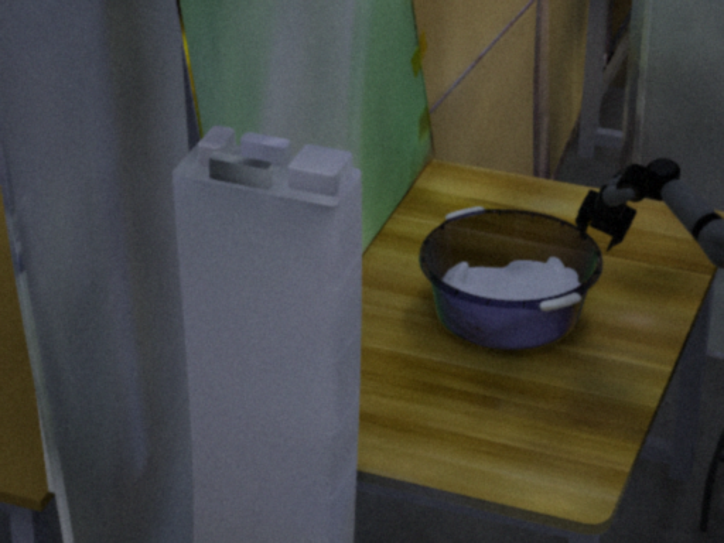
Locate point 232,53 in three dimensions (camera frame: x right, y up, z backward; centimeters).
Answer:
(-23.8, 40.3, -383.1)

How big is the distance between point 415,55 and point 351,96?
395 millimetres

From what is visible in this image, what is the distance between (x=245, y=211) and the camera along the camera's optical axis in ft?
11.49

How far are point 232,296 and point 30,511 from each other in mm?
613

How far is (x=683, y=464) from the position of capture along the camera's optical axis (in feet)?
16.53

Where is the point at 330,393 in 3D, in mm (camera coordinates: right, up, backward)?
(-56, -214, -3633)

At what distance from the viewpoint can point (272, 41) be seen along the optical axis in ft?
13.16

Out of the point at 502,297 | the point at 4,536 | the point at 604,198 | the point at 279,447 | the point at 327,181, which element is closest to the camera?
the point at 327,181

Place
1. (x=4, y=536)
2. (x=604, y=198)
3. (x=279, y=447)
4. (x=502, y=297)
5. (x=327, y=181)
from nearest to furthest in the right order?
(x=327, y=181) → (x=279, y=447) → (x=604, y=198) → (x=502, y=297) → (x=4, y=536)

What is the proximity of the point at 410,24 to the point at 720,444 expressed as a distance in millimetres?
1231

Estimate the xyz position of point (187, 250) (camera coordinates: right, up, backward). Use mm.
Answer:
(-302, 35, -3594)

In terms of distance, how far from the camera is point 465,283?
4.28m

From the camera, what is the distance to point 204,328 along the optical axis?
367.2cm

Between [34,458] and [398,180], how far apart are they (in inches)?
47.88

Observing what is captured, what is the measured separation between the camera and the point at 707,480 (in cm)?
483.7

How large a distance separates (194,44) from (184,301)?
0.45 metres

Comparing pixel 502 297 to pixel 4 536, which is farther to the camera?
pixel 4 536

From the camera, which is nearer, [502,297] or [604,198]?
[604,198]

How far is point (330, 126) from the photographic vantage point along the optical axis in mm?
4339

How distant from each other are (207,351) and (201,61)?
516mm

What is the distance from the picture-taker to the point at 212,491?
3.86 meters

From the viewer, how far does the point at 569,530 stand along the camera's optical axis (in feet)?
12.57

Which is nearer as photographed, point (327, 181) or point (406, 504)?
point (327, 181)
